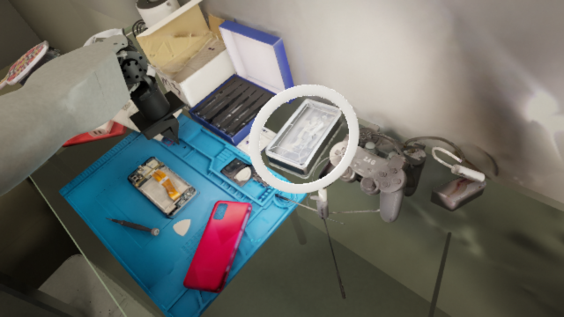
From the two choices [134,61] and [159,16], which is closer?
[134,61]

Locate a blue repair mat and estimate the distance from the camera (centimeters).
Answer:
[114, 196], 75.7 centimeters

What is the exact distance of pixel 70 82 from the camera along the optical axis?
0.515 metres

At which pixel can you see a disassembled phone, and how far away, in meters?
(168, 195), 0.724 meters

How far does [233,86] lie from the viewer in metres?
0.875

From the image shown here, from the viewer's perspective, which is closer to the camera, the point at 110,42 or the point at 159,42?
the point at 110,42

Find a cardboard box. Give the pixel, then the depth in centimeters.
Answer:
(188, 32), 86.5 centimeters

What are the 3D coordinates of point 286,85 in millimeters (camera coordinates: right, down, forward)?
(11, -158, 788)

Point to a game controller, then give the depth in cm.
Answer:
(390, 200), 56.6 cm

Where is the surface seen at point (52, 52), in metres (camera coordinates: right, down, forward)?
(-0.554, -0.256, 0.876)

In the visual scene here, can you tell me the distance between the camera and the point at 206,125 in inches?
32.24

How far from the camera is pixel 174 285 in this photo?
603 millimetres

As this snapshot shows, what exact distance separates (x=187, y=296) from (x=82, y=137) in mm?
539

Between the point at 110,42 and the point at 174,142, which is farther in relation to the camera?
the point at 174,142

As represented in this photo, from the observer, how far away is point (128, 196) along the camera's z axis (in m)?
0.749

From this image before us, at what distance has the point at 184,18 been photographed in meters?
0.838

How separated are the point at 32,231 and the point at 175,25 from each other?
149.1cm

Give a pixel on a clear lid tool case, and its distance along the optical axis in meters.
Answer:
[297,136], 0.696 meters

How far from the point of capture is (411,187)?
0.601m

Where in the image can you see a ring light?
[259, 167]

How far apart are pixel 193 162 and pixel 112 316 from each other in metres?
0.697

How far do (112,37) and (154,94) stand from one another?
0.120m

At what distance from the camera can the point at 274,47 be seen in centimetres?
70.9
